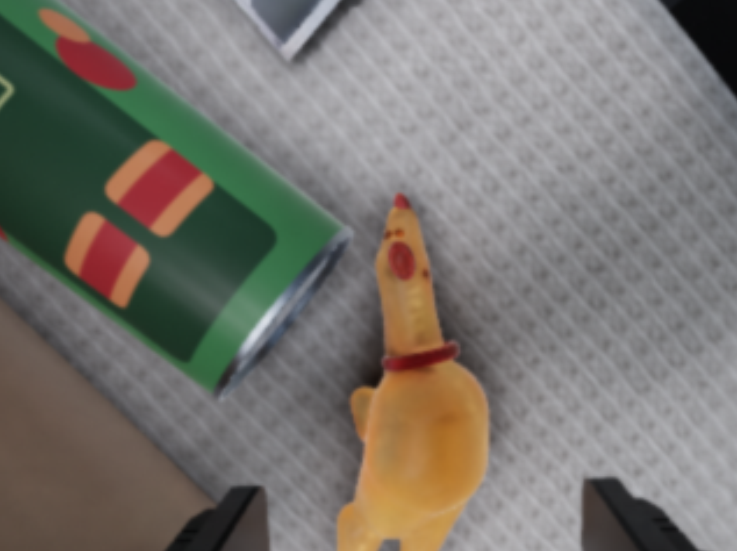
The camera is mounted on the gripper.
Along the viewing direction, how far away is the yellow rubber chicken seen at <442, 401> (mm)?
Answer: Somewhere near 198 mm.
What's the camera depth reading for the point at <484, 5> (mm)?
Answer: The point at <484, 5> sits about 221 mm away.
camera to the point at <700, 547> distance pls
Use mm.
Answer: The depth is 227 mm.
How far from the camera would you say the point at <22, 133> is (mm)?
Answer: 169 mm, roughly.
